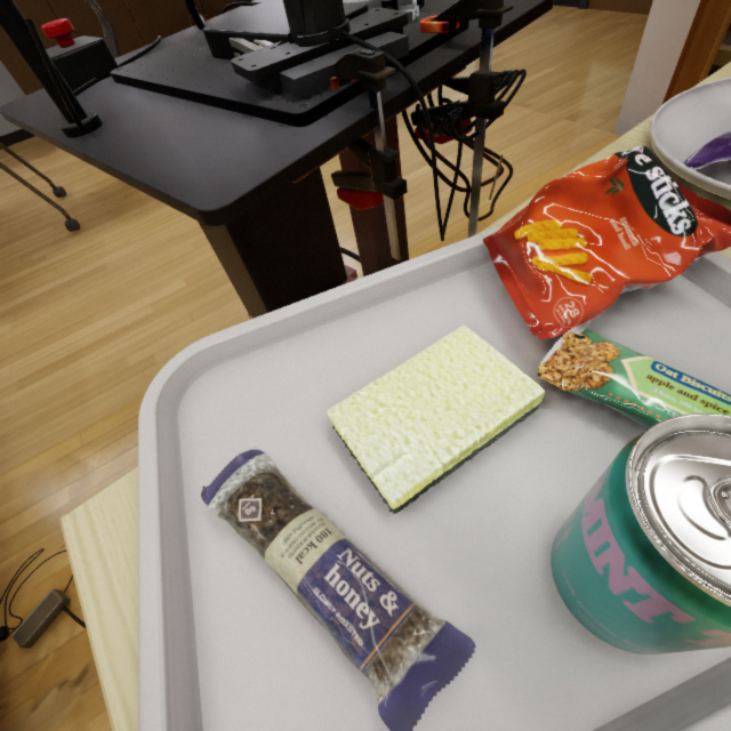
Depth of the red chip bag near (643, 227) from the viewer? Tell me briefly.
Its depth is about 25.5 cm.
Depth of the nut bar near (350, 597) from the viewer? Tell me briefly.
Its depth is about 17.9 cm.
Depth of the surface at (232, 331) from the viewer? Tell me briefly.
Its depth is about 30.5 cm.
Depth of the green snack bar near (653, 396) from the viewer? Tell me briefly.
Its depth is about 21.2 cm.
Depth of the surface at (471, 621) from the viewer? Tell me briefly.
Its depth is about 18.4 cm.
